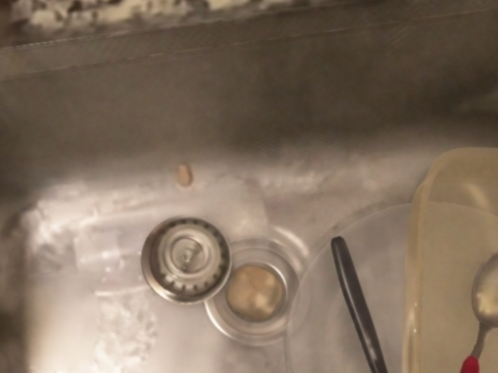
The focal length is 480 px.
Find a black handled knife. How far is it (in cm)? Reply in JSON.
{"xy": [357, 302], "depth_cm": 34.2}
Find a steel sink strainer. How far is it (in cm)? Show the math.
Position in the image: (173, 270)
Endpoints: (154, 291), (218, 227)
Span in the image = √((218 - 154)² + (291 - 227)²) = 91 px
Physical span ≈ 7.2 cm
Depth = focal length × physical span / span in the image = 480 × 7.2 / 91 = 38.0 cm
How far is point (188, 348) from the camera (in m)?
0.374
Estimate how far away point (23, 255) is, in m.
0.387
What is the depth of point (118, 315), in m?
0.379
